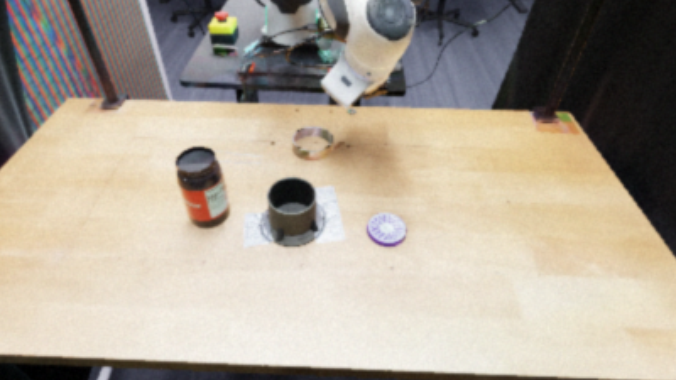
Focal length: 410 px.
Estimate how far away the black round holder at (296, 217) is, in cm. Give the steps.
Real span: about 11.4 cm
Opposite edges: (289, 177), (295, 246)
Span in the image = sqrt((295 - 289)^2 + (246 - 177)^2) = 69 px
Depth = focal length * real span / span in the image = 410 * 11.4 / 69 = 67.7 cm
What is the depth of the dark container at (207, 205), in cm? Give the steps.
Real span: about 13.8 cm
Opposite edges: (192, 147), (212, 227)
Span in the image = sqrt((212 - 192)^2 + (227 - 147)^2) = 82 px
Depth = focal length * real span / span in the image = 410 * 13.8 / 82 = 69.0 cm
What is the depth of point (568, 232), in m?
0.68
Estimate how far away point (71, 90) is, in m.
1.40
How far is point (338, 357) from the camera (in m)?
0.53
